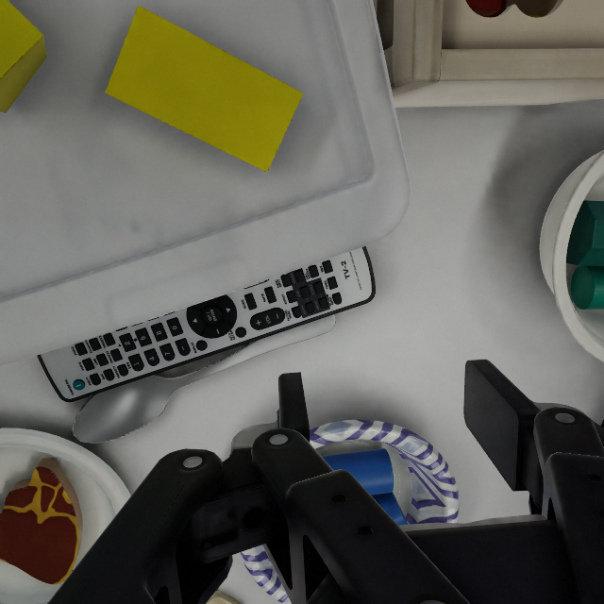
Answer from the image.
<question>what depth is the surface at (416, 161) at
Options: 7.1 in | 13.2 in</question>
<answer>13.2 in</answer>
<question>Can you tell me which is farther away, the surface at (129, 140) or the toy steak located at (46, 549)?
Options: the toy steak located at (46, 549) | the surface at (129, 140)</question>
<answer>the toy steak located at (46, 549)</answer>
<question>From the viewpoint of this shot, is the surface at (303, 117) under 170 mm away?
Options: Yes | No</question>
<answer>No</answer>
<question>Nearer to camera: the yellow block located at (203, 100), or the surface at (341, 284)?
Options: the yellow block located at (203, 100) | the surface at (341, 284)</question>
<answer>the yellow block located at (203, 100)</answer>
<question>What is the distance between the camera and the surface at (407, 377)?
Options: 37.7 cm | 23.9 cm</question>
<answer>37.7 cm</answer>
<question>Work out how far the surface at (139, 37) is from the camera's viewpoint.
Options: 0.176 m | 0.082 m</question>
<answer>0.176 m</answer>
